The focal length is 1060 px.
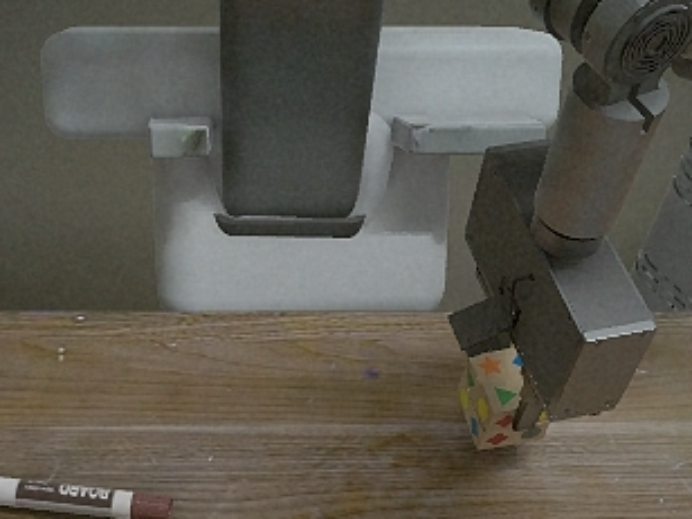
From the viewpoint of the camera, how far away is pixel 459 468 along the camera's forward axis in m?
0.767

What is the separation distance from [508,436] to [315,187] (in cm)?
40.8

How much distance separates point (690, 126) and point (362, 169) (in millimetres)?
1499

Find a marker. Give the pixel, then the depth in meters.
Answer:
(120, 506), 0.706 meters

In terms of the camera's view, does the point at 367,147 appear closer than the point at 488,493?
No

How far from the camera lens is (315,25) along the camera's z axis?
917 mm

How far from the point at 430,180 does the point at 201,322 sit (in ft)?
1.222

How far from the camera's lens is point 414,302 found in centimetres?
114.8

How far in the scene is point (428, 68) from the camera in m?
1.068

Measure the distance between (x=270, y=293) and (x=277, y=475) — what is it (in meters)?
0.391

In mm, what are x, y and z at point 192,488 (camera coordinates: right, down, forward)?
(-109, 162, 738)

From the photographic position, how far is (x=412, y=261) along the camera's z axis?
44.65 inches

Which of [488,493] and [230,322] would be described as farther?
[230,322]

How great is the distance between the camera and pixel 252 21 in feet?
2.980

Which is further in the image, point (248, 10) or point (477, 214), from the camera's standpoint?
point (248, 10)

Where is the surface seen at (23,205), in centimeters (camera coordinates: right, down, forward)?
(-63.3, -10.6, 206.3)

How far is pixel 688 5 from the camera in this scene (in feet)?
1.620

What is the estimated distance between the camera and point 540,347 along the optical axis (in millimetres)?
622
